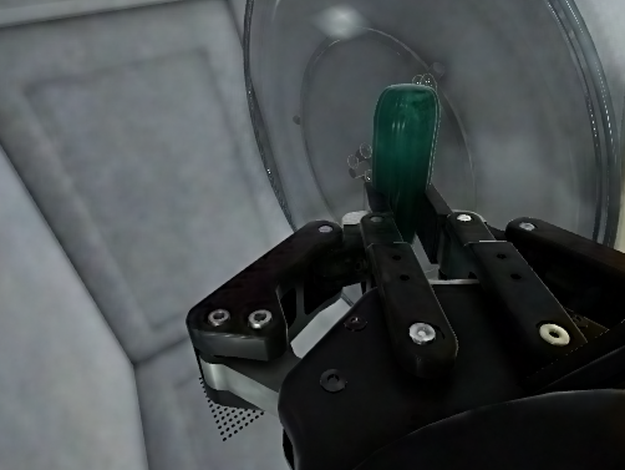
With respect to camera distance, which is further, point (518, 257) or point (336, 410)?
point (518, 257)

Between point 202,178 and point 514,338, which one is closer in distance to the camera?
point 514,338

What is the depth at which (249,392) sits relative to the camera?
8.4 cm

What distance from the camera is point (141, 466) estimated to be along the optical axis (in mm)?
251

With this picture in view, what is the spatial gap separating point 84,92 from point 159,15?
88mm

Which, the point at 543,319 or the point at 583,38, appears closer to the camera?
the point at 543,319

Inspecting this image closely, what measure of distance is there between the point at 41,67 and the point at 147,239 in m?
0.16

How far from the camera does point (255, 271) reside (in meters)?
0.10

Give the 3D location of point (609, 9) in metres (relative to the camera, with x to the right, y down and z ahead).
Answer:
(0.088, -0.067, 0.102)

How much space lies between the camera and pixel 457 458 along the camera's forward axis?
0.04 m

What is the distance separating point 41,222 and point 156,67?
15.5 cm

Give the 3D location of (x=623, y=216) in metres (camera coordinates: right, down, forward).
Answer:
(0.110, -0.007, 0.125)

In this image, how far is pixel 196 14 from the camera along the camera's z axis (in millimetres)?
303

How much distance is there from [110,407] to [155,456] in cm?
5.6

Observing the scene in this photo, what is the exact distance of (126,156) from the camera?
0.31 m

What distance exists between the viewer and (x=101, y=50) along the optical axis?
278mm

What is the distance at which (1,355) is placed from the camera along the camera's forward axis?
0.14 metres
